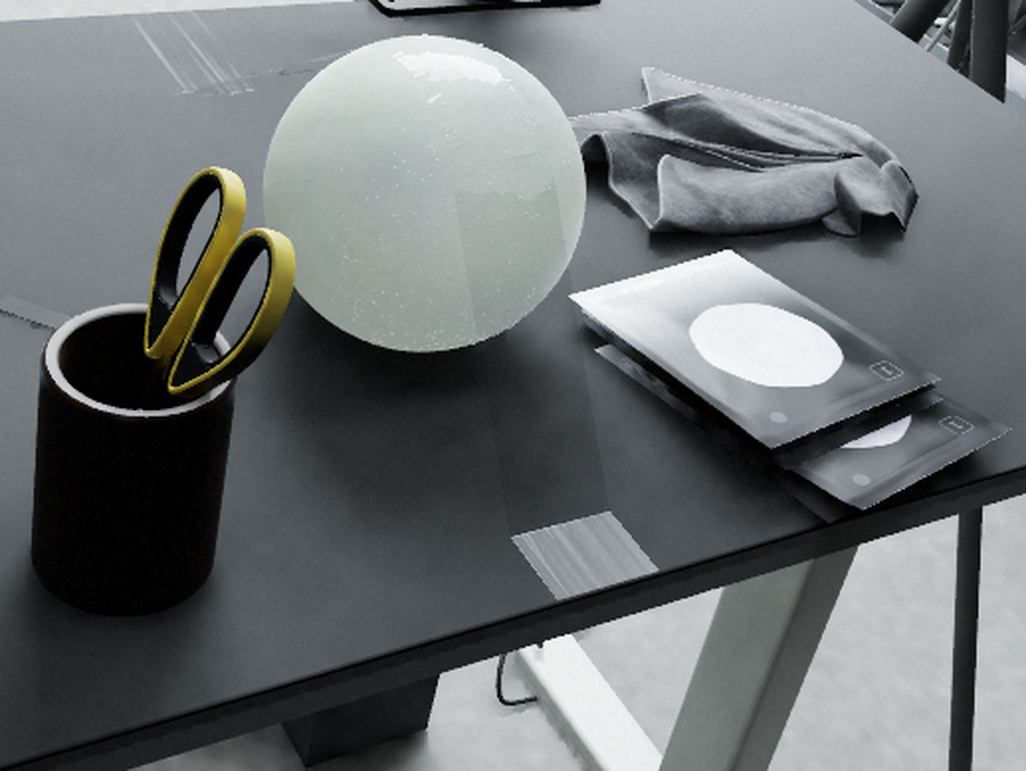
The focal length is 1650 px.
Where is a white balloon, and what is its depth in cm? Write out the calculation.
Pixel: (333, 191)
Endpoints: (300, 293), (540, 82)
Apparent size = √((540 - 300)² + (293 - 82)²) = 320 px
Real size ≈ 16.1 cm
Distance from the camera = focal length · real size / apparent size = 1650 · 16.1 / 320 = 83.0 cm
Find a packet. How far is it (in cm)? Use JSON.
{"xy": [712, 326], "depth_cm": 92.2}
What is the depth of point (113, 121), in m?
1.027
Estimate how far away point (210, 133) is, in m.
1.038
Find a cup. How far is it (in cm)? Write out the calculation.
Pixel: (127, 518)
Endpoints: (126, 616), (142, 303)
Apparent size = √((142 - 126)² + (616 - 303)²) = 313 px
Real size ≈ 13.0 cm
Distance from the camera = focal length · real size / apparent size = 1650 · 13.0 / 313 = 68.5 cm
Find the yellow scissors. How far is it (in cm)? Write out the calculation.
Pixel: (210, 304)
Endpoints: (199, 396), (241, 184)
Apparent size = √((241 - 199)² + (396 - 184)²) = 216 px
Real size ≈ 8.6 cm
Distance from the camera = focal length · real size / apparent size = 1650 · 8.6 / 216 = 65.7 cm
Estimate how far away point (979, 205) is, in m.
1.170
